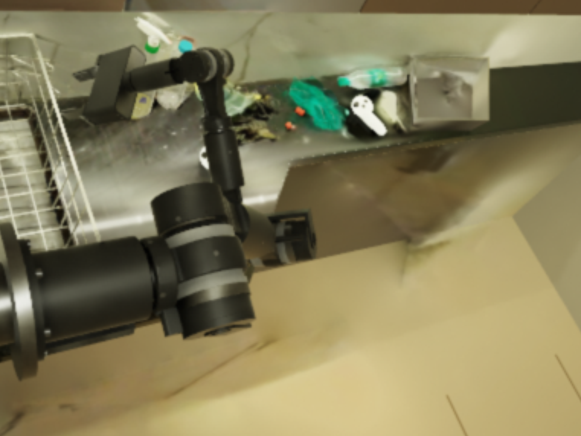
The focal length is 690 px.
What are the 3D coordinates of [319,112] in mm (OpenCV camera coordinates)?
(81, -295, 1903)

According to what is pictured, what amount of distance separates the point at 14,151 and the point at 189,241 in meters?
0.89

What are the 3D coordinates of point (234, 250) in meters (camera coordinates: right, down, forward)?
(-0.070, 0.040, 0.856)

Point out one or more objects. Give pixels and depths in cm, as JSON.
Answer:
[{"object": "green net", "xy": [325, 102], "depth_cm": 195.2}, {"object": "grey rectangular container", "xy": [433, 84], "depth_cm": 218.2}]

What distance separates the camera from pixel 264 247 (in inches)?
43.69

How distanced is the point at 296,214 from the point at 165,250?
0.45 metres

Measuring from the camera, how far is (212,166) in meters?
1.24

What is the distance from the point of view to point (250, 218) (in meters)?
1.02

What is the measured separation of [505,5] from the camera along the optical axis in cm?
143.7

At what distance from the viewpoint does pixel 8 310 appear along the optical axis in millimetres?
734

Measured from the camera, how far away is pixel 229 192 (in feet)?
4.11

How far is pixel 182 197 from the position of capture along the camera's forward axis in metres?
0.86

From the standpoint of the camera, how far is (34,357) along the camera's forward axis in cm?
72.3
